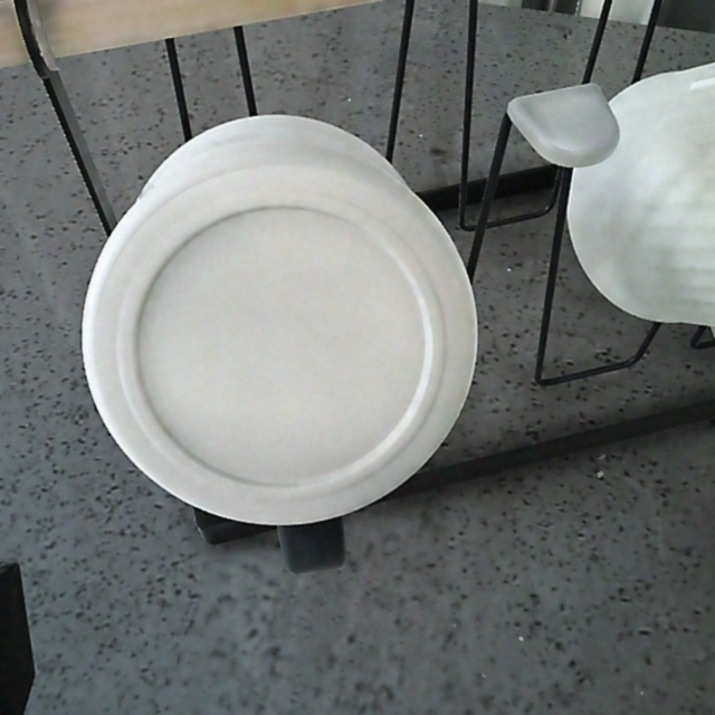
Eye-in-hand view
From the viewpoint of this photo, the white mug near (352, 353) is 186 mm away.
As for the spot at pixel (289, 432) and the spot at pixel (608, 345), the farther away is the spot at pixel (608, 345).
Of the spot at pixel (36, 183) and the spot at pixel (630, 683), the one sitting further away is the spot at pixel (36, 183).
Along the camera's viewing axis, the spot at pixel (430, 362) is 187 mm out.
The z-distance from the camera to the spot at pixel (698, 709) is 275 mm.
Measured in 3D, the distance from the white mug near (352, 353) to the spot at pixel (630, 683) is 169 mm.
